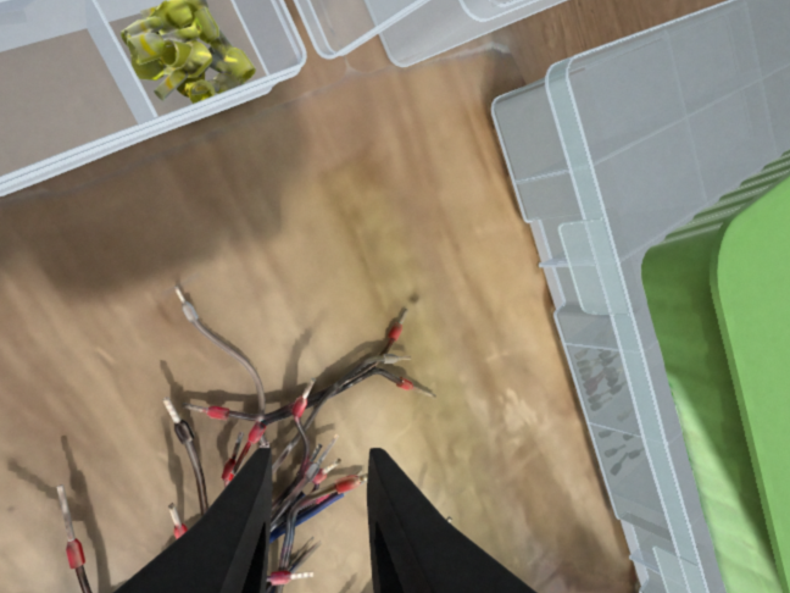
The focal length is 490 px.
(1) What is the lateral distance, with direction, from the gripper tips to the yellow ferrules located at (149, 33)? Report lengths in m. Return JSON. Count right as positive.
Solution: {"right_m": -0.048}
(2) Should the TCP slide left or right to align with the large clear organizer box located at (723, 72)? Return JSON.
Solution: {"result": "right"}
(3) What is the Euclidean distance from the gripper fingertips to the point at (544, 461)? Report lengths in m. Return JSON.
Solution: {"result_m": 0.173}
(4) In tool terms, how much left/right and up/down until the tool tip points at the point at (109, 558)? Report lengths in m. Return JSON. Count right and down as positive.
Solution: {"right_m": -0.066, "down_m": 0.058}
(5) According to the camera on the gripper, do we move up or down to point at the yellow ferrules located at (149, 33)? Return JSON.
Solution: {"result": "up"}
